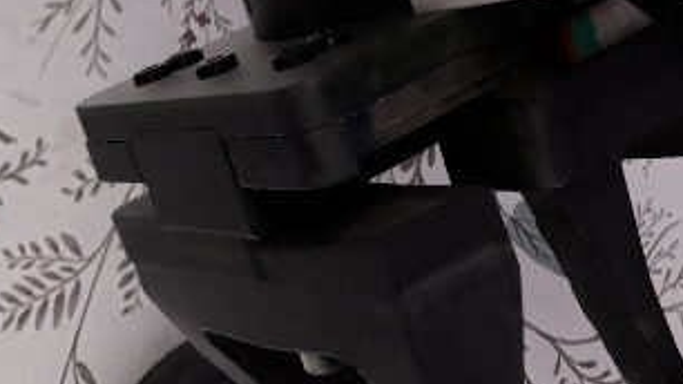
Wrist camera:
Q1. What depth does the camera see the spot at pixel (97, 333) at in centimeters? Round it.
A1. 31

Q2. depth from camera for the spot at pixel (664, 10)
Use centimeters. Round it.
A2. 16

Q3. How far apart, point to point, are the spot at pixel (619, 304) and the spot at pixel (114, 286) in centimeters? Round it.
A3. 13

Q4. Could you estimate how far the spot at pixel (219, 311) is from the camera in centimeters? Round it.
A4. 18

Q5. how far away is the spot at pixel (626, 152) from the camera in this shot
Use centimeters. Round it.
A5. 22

